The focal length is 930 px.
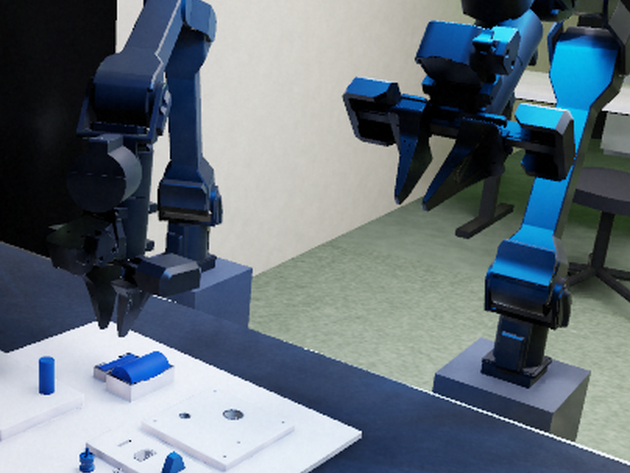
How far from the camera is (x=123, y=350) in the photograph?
1058 mm

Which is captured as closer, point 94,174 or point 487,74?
point 487,74

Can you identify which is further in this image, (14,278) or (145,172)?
(14,278)

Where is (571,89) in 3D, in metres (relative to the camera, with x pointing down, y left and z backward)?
(-0.160, -0.279, -1.061)

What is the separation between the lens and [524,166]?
2.515ft

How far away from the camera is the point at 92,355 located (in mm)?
1038

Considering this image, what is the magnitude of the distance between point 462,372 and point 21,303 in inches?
22.22

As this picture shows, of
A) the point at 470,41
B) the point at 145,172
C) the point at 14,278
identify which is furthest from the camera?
the point at 14,278

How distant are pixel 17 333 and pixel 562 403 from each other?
639 millimetres

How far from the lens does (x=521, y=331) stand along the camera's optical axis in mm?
1080

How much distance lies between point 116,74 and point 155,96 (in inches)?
1.73

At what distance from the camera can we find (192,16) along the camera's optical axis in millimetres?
1073

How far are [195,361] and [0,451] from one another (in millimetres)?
277

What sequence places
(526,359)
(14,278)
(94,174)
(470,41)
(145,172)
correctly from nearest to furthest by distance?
(470,41) < (94,174) < (145,172) < (526,359) < (14,278)

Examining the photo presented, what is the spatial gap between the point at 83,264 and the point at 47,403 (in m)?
0.147

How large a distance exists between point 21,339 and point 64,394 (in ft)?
0.614

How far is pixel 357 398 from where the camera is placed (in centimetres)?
101.9

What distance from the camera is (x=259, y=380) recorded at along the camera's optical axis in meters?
1.037

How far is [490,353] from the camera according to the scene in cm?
112.6

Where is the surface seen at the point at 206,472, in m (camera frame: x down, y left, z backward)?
(0.212, 0.097, -0.819)

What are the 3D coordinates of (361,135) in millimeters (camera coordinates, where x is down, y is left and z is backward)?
(-89, -40, -832)

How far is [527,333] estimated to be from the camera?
3.532ft

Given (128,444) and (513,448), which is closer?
(128,444)
